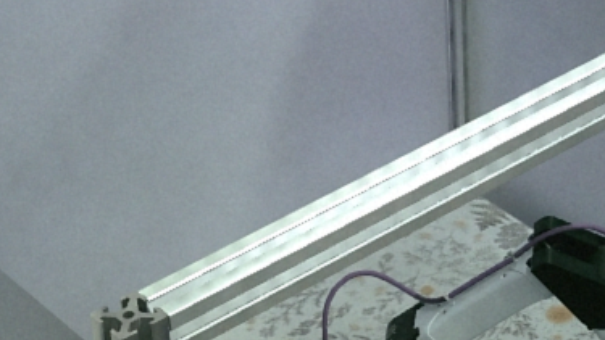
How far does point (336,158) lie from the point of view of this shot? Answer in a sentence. It's about 322 centimeters away.
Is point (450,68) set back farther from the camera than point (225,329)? yes
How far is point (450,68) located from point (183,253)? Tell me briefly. roughly 51 centimeters
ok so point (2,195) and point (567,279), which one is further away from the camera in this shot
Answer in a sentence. Point (2,195), it's more distant.
